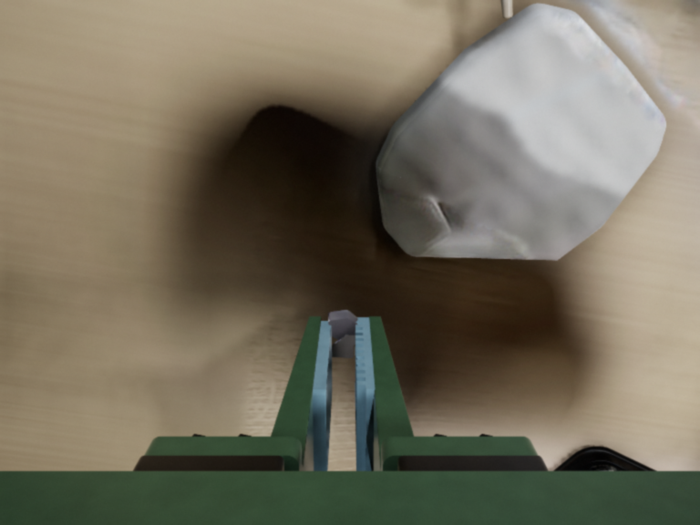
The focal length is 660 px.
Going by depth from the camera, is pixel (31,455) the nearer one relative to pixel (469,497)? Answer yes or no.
No

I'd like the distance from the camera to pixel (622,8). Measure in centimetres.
Around 16 cm

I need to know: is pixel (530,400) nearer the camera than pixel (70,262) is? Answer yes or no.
No

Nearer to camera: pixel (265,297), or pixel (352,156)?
Pixel (352,156)

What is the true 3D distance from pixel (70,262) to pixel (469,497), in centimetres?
Around 16 cm

